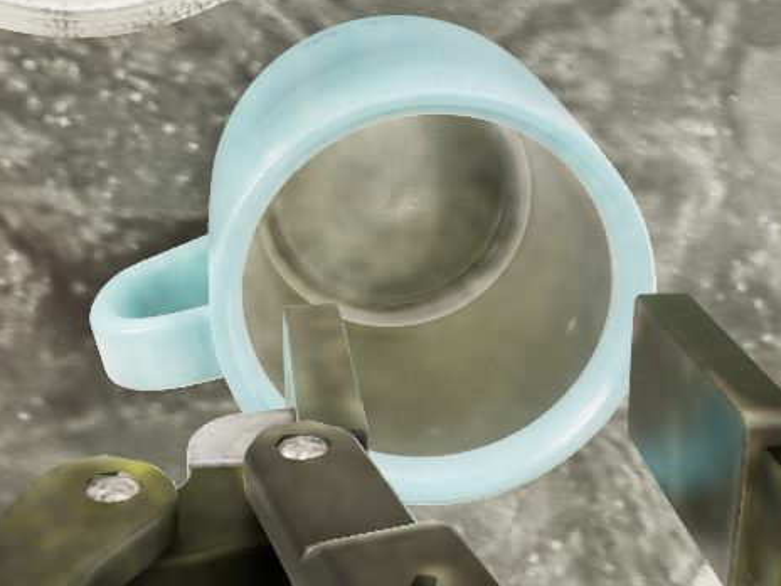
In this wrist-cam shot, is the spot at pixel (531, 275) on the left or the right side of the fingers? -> right
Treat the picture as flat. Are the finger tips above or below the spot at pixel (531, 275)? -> below
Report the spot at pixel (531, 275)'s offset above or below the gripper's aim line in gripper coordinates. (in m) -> 0.031 m down
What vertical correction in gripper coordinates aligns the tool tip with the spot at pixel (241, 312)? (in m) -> 0.018 m down
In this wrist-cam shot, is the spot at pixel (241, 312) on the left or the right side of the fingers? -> left
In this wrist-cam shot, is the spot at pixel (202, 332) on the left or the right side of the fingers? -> left
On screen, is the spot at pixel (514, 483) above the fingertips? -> no
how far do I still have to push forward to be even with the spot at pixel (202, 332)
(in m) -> 0.062 m
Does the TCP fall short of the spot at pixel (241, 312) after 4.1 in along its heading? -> no
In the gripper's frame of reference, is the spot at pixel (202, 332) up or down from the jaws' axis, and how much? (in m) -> 0.023 m down
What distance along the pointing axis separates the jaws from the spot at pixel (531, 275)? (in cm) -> 10.9 cm
